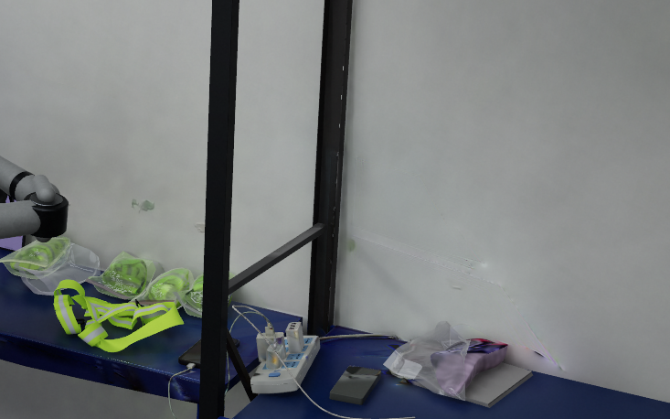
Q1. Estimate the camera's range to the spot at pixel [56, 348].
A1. about 3.7 meters

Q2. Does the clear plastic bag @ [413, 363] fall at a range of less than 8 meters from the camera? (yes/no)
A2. yes

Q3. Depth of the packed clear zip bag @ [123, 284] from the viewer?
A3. about 4.0 meters

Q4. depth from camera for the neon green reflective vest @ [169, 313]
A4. about 3.8 meters

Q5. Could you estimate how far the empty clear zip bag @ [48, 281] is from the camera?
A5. about 4.0 meters

